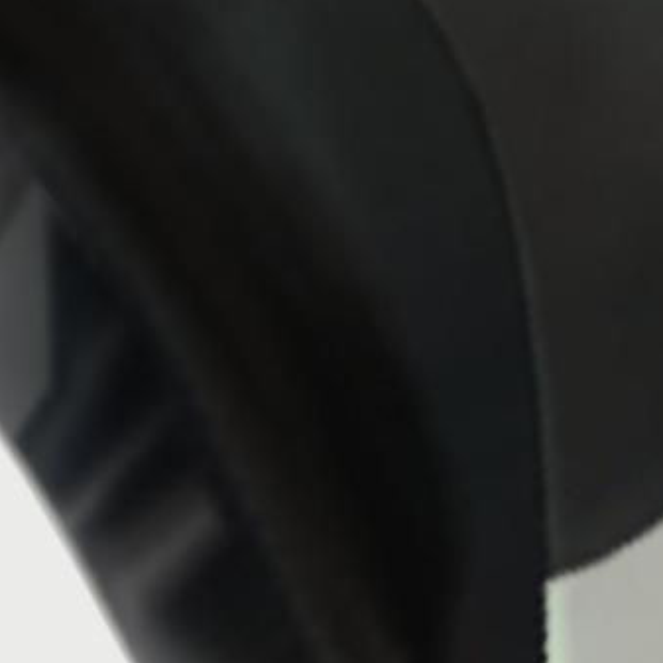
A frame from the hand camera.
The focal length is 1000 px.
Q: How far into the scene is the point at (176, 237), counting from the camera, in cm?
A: 6.5 centimeters
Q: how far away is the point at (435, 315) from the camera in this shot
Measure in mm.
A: 66 millimeters
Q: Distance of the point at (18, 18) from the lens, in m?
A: 0.067 meters
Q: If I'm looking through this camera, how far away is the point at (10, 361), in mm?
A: 78 millimeters
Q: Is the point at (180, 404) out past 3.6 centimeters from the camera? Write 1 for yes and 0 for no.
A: 1
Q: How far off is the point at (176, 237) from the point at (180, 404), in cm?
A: 1.1 centimeters
